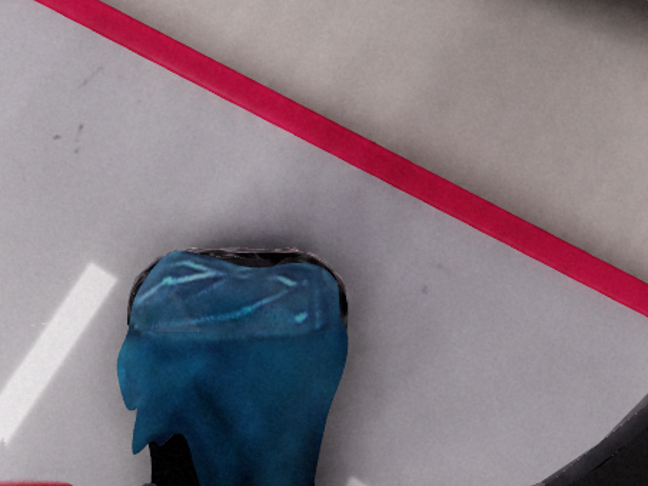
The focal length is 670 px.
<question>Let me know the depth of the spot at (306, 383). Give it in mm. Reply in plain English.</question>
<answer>From where the picture was taken, the spot at (306, 383) is about 102 millimeters away.</answer>
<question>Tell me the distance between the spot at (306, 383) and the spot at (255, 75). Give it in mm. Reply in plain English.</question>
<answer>distance from the spot at (306, 383) to the spot at (255, 75) is roughly 63 millimeters</answer>
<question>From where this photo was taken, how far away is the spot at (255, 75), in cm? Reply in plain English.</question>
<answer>The camera sees the spot at (255, 75) at a depth of 13.2 centimeters.</answer>
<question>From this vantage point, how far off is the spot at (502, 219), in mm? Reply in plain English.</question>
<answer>Looking through the camera, the spot at (502, 219) is about 128 millimeters away.</answer>
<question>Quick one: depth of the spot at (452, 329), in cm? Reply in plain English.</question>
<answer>The camera sees the spot at (452, 329) at a depth of 12.5 centimeters.</answer>
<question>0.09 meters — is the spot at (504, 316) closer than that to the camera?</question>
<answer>no</answer>
